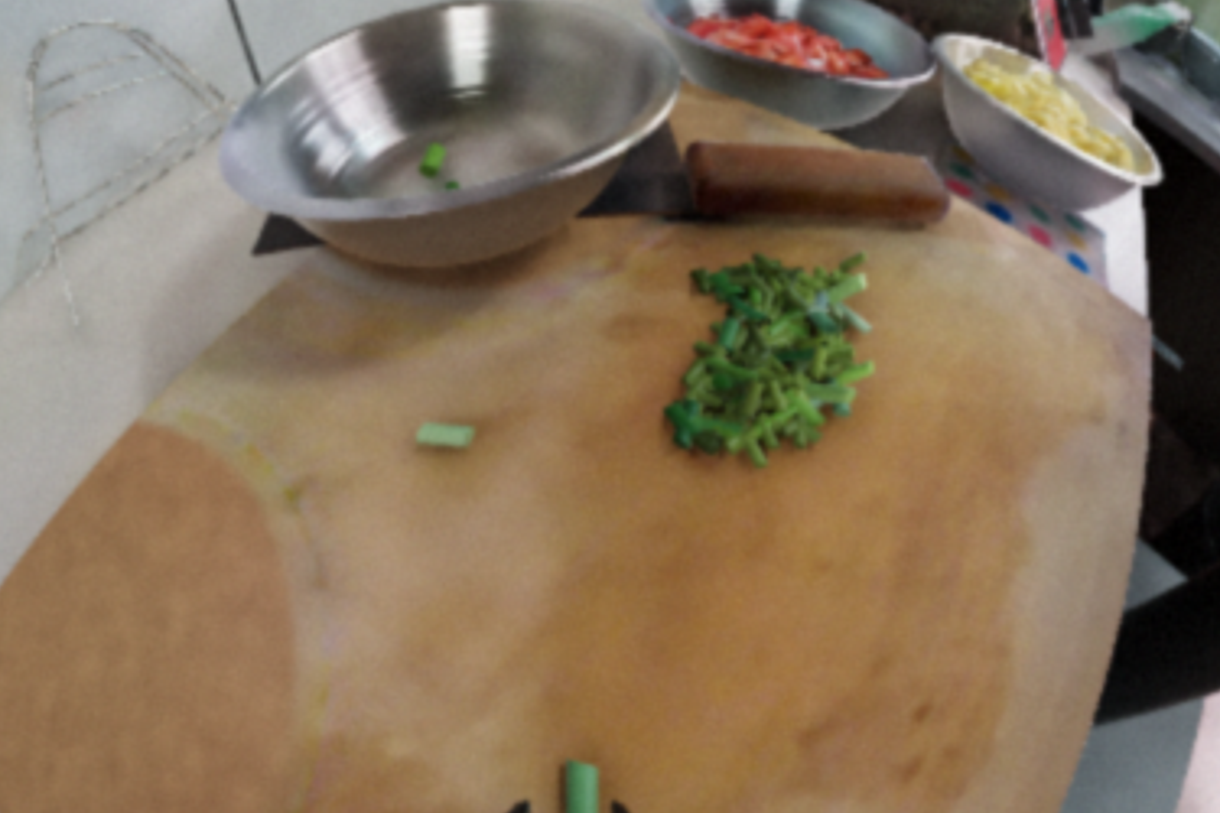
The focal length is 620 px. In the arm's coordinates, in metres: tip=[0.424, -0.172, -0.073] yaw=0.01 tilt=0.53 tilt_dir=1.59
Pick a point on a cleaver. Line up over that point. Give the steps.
Cleaver: pixel (655, 180)
Where the gripper would land: (572, 805)
Error right in the picture: about 0.030 m
Error up in the picture: about 0.218 m
Picture right, in the arm's axes = (cos(yaw), sin(yaw)) = (cos(0.01), sin(0.01)) = (1.000, 0.010)
Picture up, in the arm's axes = (-sin(yaw), cos(yaw)) = (-0.010, 1.000)
Move = error right * picture right + error up * picture up = 0.030 * (1.000, 0.010) + 0.218 * (-0.010, 1.000) = (0.028, 0.218) m
Target = tip + move = (0.424, -0.172) + (0.028, 0.218) = (0.452, 0.046) m
Length of the move = sqrt(0.028^2 + 0.218^2) = 0.220 m
Already lined up (within 0.02 m)? 0.220 >= 0.02, so no
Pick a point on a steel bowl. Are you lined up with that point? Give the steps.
Steel bowl: pixel (544, 118)
Where the gripper would land: (572, 805)
Error right in the picture: about -0.016 m
Error up in the picture: about 0.258 m
Picture right, in the arm's axes = (cos(yaw), sin(yaw)) = (cos(0.01), sin(0.01)) = (1.000, 0.010)
Picture up, in the arm's axes = (-sin(yaw), cos(yaw)) = (-0.010, 1.000)
Move = error right * picture right + error up * picture up = -0.016 * (1.000, 0.010) + 0.258 * (-0.010, 1.000) = (-0.019, 0.258) m
Target = tip + move = (0.424, -0.172) + (-0.019, 0.258) = (0.405, 0.086) m
Length of the move = sqrt((-0.019)^2 + 0.258^2) = 0.259 m
Lined up (within 0.02 m)? 0.259 >= 0.02, so no
